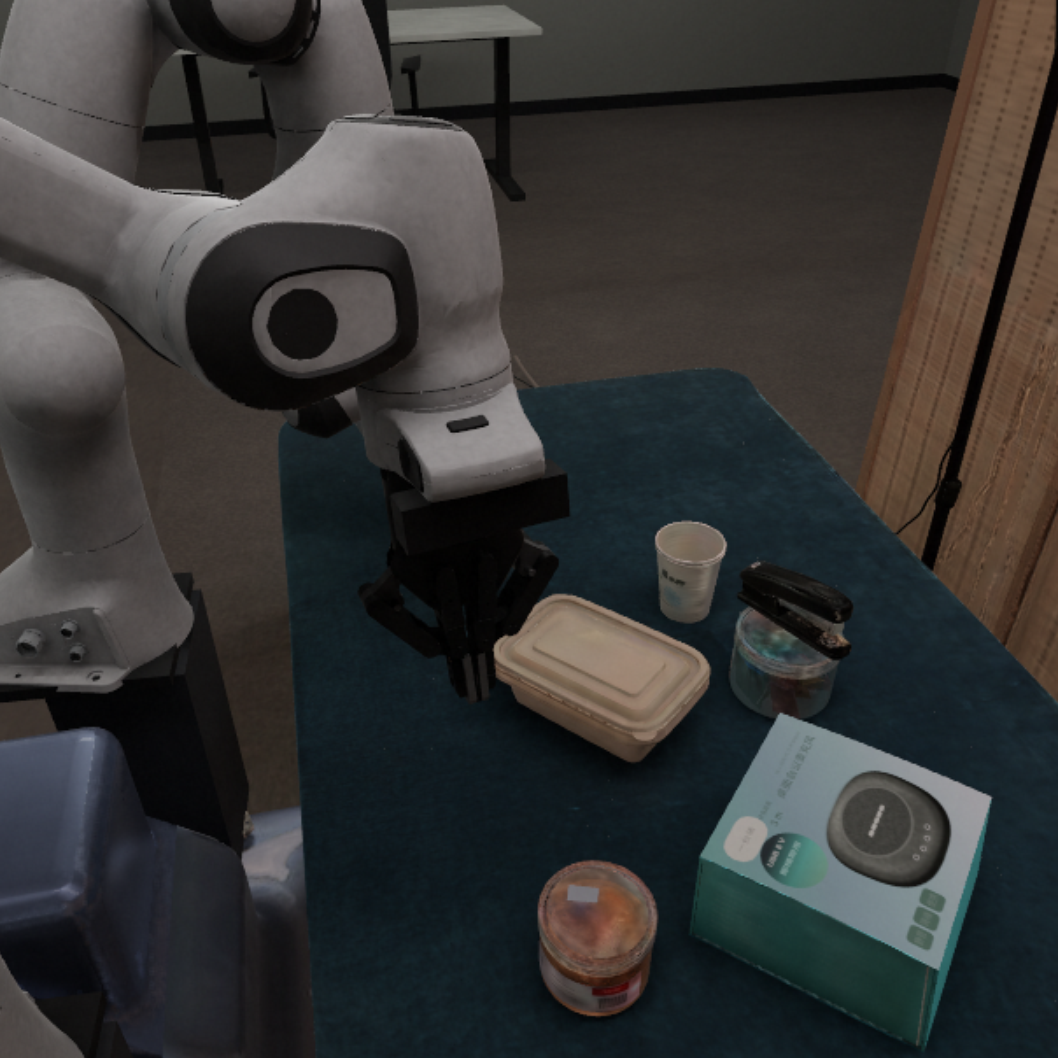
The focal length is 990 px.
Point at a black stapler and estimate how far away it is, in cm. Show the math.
Pixel: (804, 594)
Edge pixels: (744, 568), (842, 630)
Size in the image = sqrt((842 - 744)**2 + (630 - 568)**2) = 116 px
Real size ~ 10.8 cm
Depth = focal length * real size / size in the image = 990 * 10.8 / 116 = 92.2 cm
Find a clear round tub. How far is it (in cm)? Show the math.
Pixel: (792, 696)
Edge pixels: (728, 673), (830, 698)
Size in the image = sqrt((830 - 728)**2 + (698 - 673)**2) = 105 px
Real size ~ 9.5 cm
Depth = focal length * real size / size in the image = 990 * 9.5 / 105 = 89.6 cm
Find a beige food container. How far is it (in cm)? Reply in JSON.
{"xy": [531, 698], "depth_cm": 92.2}
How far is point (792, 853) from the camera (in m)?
0.692
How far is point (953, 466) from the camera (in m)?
1.487
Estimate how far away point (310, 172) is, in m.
0.464
